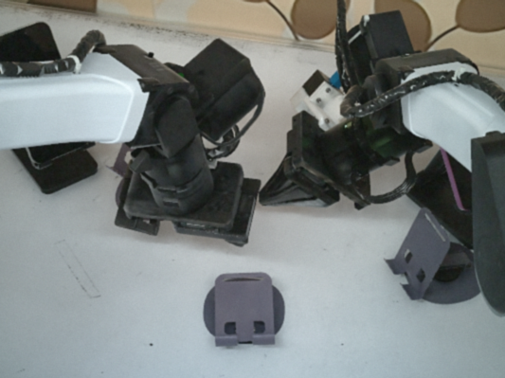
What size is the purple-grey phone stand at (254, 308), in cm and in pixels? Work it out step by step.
True size: about 8.3 cm
Edge pixels: (203, 310), (285, 307)
Apparent size = sqrt((285 - 203)^2 + (310 - 307)^2) = 82 px
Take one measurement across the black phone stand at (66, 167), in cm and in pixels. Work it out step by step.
True size: about 7.9 cm
Edge pixels: (26, 171), (97, 165)
Apparent size = sqrt((97 - 26)^2 + (171 - 165)^2) = 71 px
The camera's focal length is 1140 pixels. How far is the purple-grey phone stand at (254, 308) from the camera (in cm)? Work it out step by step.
Distance from the camera = focal length * true size / apparent size = 1140 * 8.3 / 82 = 115.4 cm
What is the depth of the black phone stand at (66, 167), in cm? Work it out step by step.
Distance from the camera = focal length * true size / apparent size = 1140 * 7.9 / 71 = 126.8 cm
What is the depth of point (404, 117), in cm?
97.1
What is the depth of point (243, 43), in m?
1.459
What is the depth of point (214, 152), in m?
1.038
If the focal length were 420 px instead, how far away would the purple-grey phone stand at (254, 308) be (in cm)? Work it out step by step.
Distance from the camera = focal length * true size / apparent size = 420 * 8.3 / 82 = 42.5 cm
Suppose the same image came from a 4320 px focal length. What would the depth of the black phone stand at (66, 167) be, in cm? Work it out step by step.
Distance from the camera = focal length * true size / apparent size = 4320 * 7.9 / 71 = 480.7 cm
